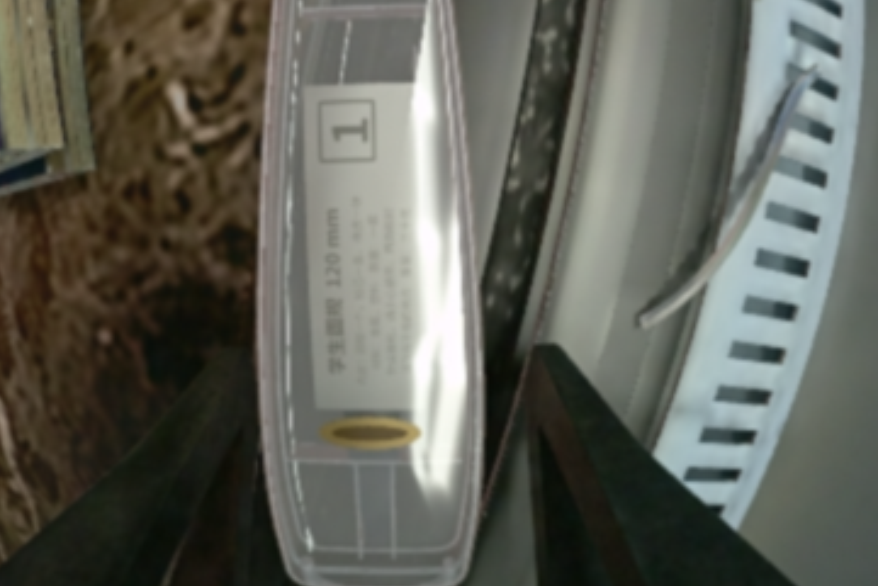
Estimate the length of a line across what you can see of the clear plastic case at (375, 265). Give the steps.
Actual span ≈ 3.8 cm
Edges: (257, 265), (479, 265)
Span in the image = 479 − 257 = 222 px
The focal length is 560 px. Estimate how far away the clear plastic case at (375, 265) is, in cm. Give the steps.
Distance = focal length × actual span / span in the image = 560 × 3.8 / 222 = 9.6 cm
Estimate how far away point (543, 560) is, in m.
0.082
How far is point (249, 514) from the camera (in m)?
0.093
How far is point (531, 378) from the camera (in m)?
0.098
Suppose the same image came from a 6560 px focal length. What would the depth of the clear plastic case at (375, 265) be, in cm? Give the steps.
Distance = focal length × actual span / span in the image = 6560 × 3.8 / 222 = 112.3 cm
